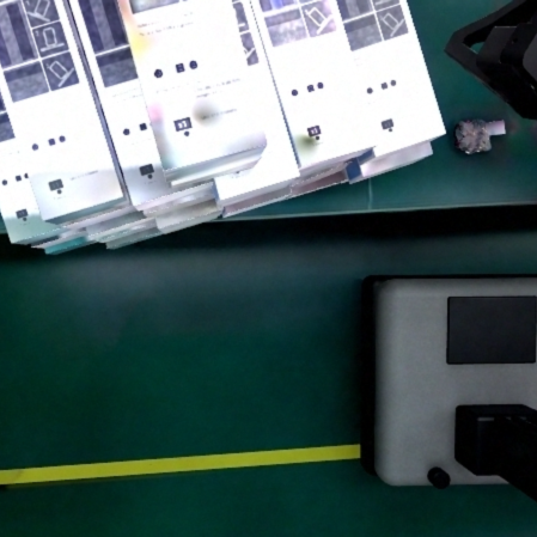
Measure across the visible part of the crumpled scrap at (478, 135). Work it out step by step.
Physical size ≈ 6.2 cm
Edges: (454, 138), (504, 132)
Size in the image = sqrt((504 - 454)^2 + (138 - 132)^2) = 50 px
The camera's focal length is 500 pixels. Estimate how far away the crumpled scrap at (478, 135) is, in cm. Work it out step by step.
Distance from the camera = focal length * physical size / size in the image = 500 * 6.2 / 50 = 62.0 cm
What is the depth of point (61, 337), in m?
1.29
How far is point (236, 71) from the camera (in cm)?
29.8
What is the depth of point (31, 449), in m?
1.30
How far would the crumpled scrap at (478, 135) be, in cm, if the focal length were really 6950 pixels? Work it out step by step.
Distance from the camera = focal length * physical size / size in the image = 6950 * 6.2 / 50 = 861.8 cm
